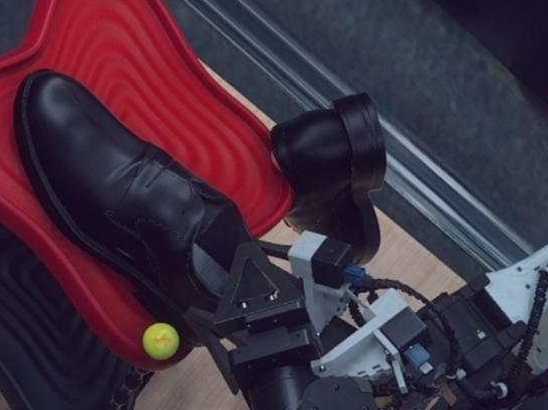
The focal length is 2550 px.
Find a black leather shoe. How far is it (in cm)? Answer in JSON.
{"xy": [326, 143], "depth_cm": 232.0}
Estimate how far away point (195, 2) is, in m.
3.705
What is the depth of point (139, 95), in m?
2.278
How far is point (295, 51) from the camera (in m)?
3.700
